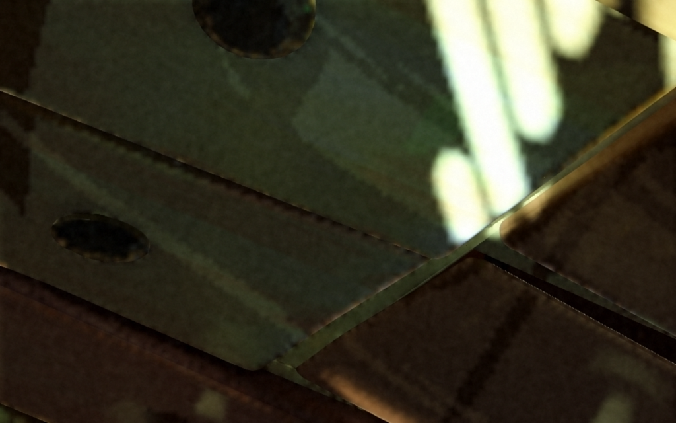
Which of the two, pixel x=595, y=182 or pixel x=4, y=238, is further from the camera?

pixel x=4, y=238

Judging from the image, how far is pixel x=371, y=201 from pixel x=595, y=182? Measure in mm.

61

Measure the straight-line distance from pixel x=664, y=253 to pixel x=4, y=238. Measure in mm.

231

Work out how far pixel x=57, y=123 is from the camera's viewpoint. Measure in mm.

480

Between pixel x=22, y=112 and pixel x=302, y=394, which is further from where the shot was taken?

pixel x=302, y=394

